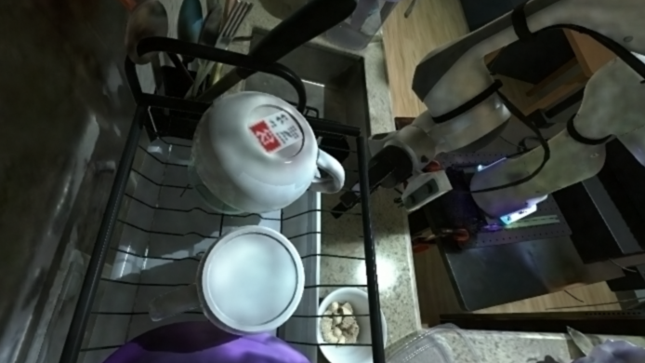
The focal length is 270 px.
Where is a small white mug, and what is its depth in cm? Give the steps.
Pixel: (227, 288)
Endpoints: (200, 258), (268, 331)
Size in the image = sqrt((268 - 200)^2 + (331 - 258)^2) = 100 px
Real size: about 6.5 cm
Distance = focal length * real size / size in the image = 270 * 6.5 / 100 = 17.6 cm
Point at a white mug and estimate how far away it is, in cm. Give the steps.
Pixel: (266, 143)
Endpoints: (216, 101), (293, 201)
Size in the image = sqrt((293 - 216)^2 + (201 - 101)^2) = 126 px
Real size: about 10.1 cm
Distance = focal length * real size / size in the image = 270 * 10.1 / 126 = 21.6 cm
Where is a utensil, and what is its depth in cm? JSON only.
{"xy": [215, 14], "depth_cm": 22.0}
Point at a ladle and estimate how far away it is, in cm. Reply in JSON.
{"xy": [148, 13], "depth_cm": 20.7}
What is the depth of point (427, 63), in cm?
43.0
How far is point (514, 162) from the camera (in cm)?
67.8
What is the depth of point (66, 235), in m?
0.253
